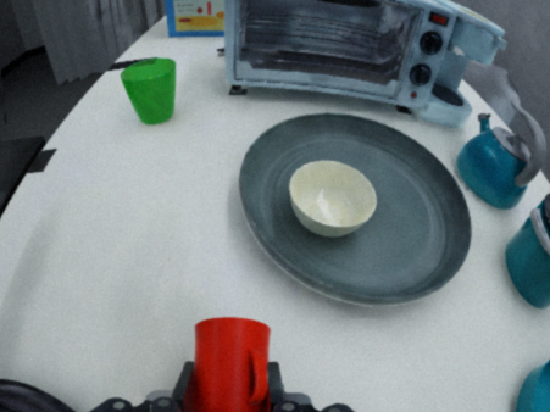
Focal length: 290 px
Robot, is the kettle lid at (504, 138) under 30 cm from your finger tips? Write 1 for yes and 0 for no.
Answer:
0
Is the light blue toaster oven at (337, 27) less than 20 cm away from the gripper tips or not? Write 1 for yes and 0 for no.
Answer:
0
Side of the green cup at (137, 82) with respect to the end effector: left or right?
Answer:
left
What distance lies between the teal kettle at (484, 152) and the tips of the gripper?
Answer:
39.6 cm
remaining TCP advance to the green cup at (137, 82)?
Answer:
18.4 cm
In the wrist cam view, is the green cup at (137, 82) up or down from where the gripper points, and by how much?
Answer:
up 25.0 cm
